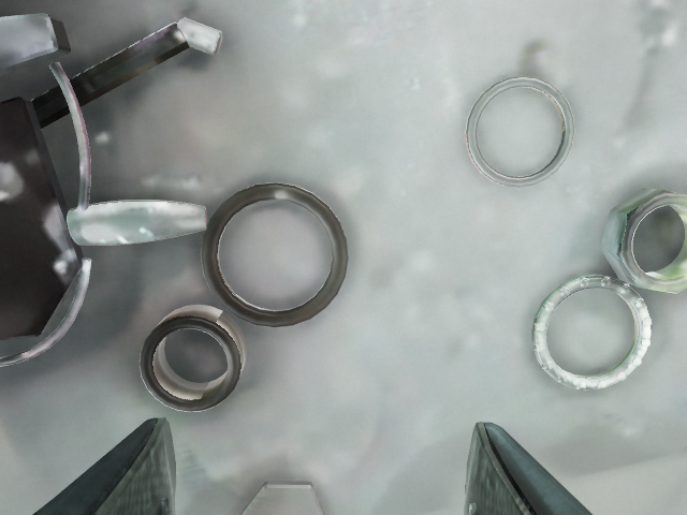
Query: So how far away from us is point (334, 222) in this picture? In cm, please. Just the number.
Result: 17.7
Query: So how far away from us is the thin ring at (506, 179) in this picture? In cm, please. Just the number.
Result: 17.8
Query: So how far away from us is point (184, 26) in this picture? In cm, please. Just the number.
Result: 16.3
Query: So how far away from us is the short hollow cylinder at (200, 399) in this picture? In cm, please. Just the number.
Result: 17.5
